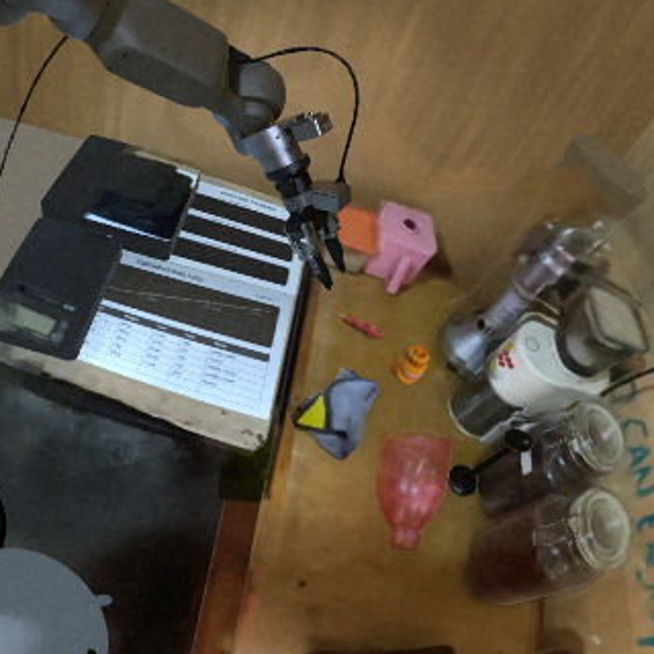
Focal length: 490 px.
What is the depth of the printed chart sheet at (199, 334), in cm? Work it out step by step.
Physical size: about 26.1 cm
Endpoints: (99, 306), (279, 358)
Apparent size = sqrt((279 - 99)^2 + (358 - 306)^2) = 187 px
Distance = focal length * physical size / apparent size = 490 * 26.1 / 187 = 68.4 cm
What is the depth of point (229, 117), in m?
0.621
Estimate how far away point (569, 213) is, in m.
0.563
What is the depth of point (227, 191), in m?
0.864
